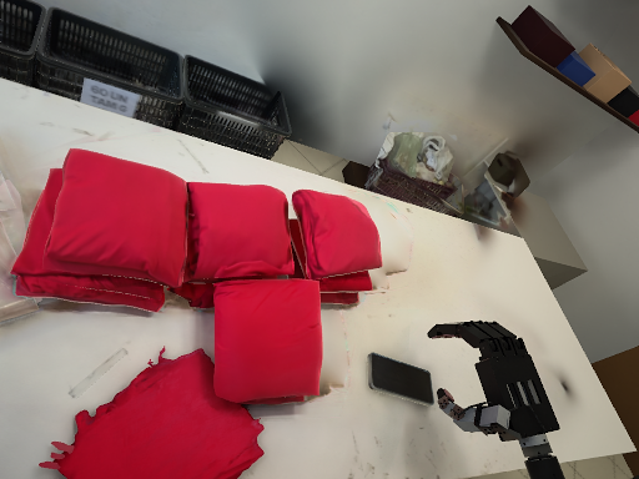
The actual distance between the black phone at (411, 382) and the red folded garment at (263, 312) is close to 422 millimeters.
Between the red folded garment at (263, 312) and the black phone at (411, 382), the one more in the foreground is the red folded garment.
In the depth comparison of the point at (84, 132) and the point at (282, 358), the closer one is the point at (282, 358).
